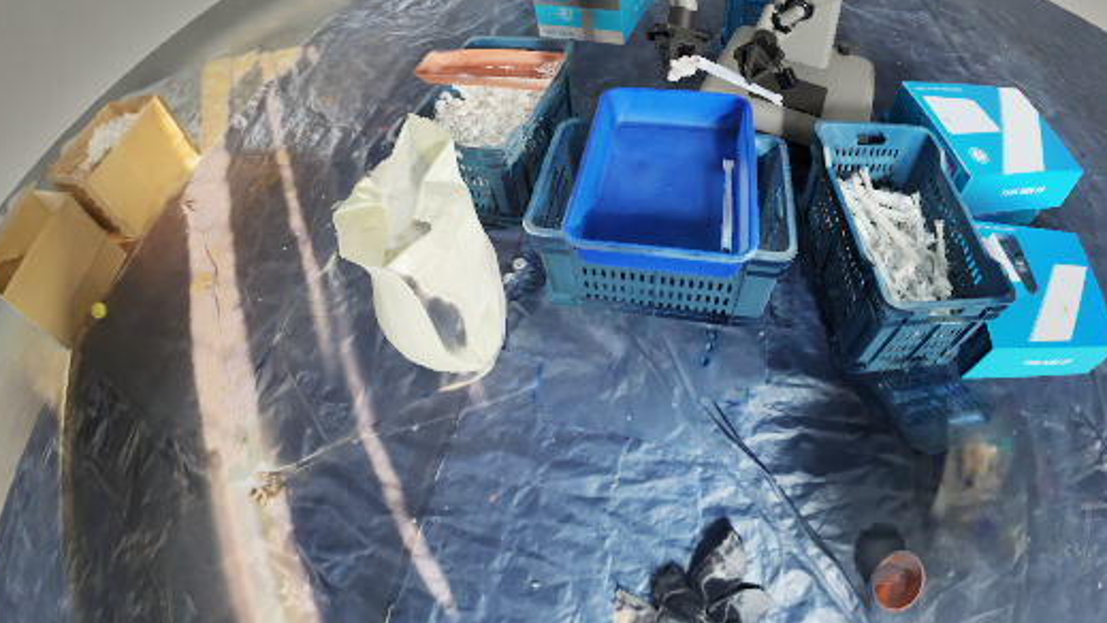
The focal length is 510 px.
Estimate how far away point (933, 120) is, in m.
0.956
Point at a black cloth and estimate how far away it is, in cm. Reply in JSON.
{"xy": [713, 574], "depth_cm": 72.4}
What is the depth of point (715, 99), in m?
1.002
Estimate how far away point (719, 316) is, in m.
1.025
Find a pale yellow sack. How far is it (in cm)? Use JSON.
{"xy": [421, 257], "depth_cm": 84.2}
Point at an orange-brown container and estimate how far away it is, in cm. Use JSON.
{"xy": [523, 65], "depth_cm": 130.8}
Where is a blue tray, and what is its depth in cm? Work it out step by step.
Pixel: (655, 222)
Opposite edges: (578, 170), (756, 188)
Size in the image = √((756 − 578)² + (188 − 170)²) = 179 px
Real size ≈ 32.3 cm
Distance = focal length × real size ÷ size in the image = 510 × 32.3 ÷ 179 = 92.0 cm
